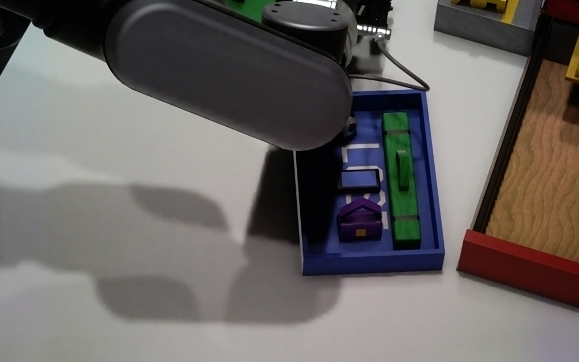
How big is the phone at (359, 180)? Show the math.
True span ≈ 3.4 cm
Edges: (334, 182), (379, 180)
Span in pixels = √((379 − 334)² + (182 − 180)²) = 45 px
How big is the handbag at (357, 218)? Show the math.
True span ≈ 3.5 cm
Edges: (336, 220), (381, 217)
Span in pixels = √((381 − 336)² + (220 − 217)²) = 45 px
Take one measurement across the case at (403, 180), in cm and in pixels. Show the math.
True span ≈ 2.2 cm
Edges: (386, 182), (415, 179)
Span in pixels = √((415 − 386)² + (182 − 179)²) = 29 px
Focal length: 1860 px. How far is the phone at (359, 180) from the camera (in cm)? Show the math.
Distance from the camera = focal length × true span ÷ span in pixels = 1860 × 3.4 ÷ 45 = 140.5 cm
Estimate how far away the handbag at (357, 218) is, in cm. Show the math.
Distance from the camera = focal length × true span ÷ span in pixels = 1860 × 3.5 ÷ 45 = 144.7 cm
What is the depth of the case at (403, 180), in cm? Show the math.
Distance from the camera = focal length × true span ÷ span in pixels = 1860 × 2.2 ÷ 29 = 141.1 cm
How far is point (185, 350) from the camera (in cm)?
134.0
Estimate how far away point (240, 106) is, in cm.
117.0
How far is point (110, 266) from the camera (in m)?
1.38
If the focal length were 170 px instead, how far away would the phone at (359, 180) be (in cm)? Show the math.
Distance from the camera = focal length × true span ÷ span in pixels = 170 × 3.4 ÷ 45 = 12.8 cm
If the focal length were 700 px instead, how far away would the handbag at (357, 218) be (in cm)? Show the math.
Distance from the camera = focal length × true span ÷ span in pixels = 700 × 3.5 ÷ 45 = 54.4 cm
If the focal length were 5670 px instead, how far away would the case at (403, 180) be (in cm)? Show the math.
Distance from the camera = focal length × true span ÷ span in pixels = 5670 × 2.2 ÷ 29 = 430.1 cm
